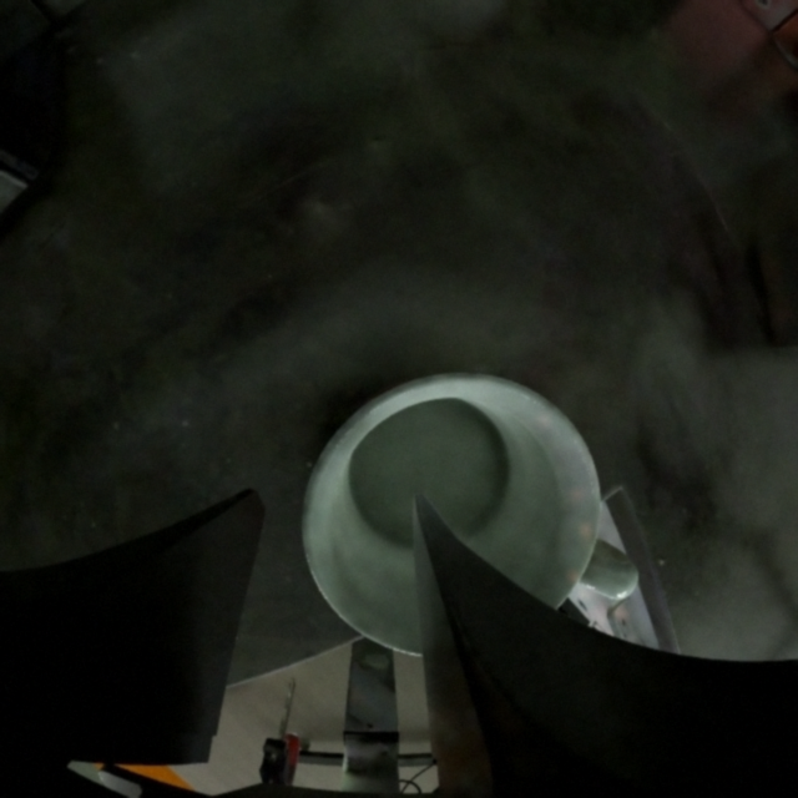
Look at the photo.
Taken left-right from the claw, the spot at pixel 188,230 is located 10 cm left.
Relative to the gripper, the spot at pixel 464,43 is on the right.
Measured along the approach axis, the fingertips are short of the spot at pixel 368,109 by 20 cm.
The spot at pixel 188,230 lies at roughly 20 cm from the camera.
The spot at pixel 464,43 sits 20 cm from the camera.
